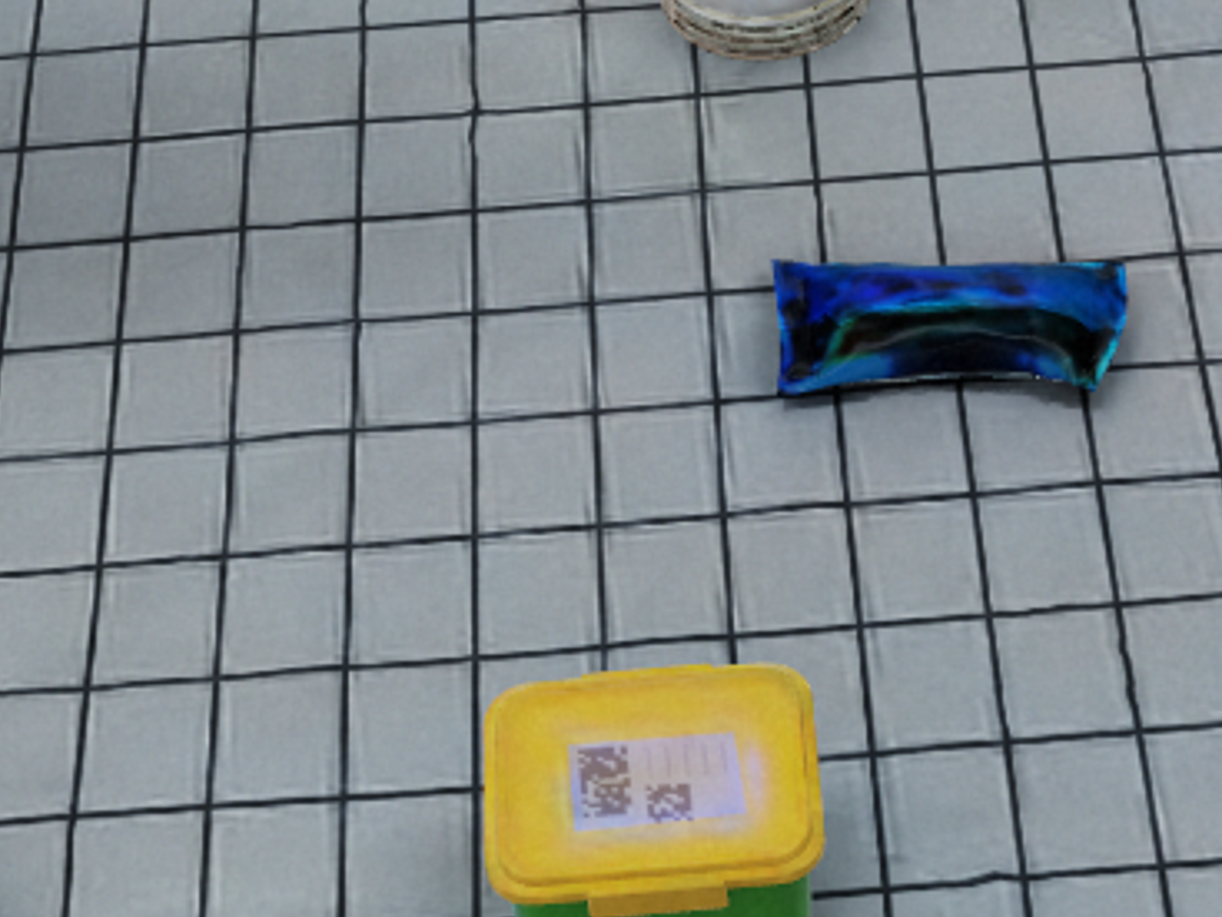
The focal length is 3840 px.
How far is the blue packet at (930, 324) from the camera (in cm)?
119.1
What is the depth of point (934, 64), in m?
1.298
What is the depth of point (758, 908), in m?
1.007
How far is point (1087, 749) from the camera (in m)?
1.088
